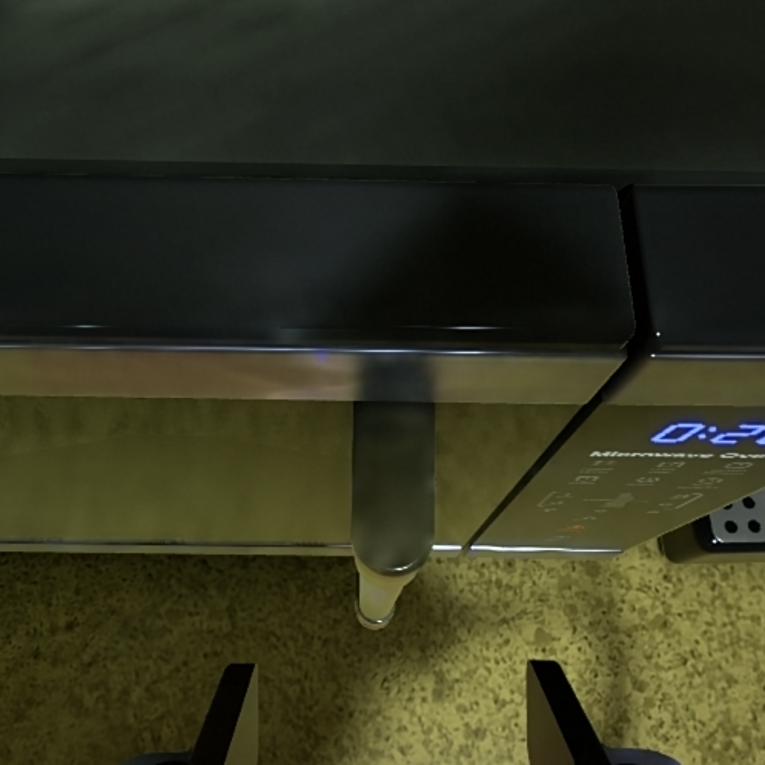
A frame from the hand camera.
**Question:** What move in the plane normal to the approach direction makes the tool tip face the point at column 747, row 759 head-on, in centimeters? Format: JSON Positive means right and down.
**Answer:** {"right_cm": 17.6, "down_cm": 13.5}

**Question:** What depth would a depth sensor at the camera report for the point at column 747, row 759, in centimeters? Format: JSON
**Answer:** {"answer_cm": 36.1}

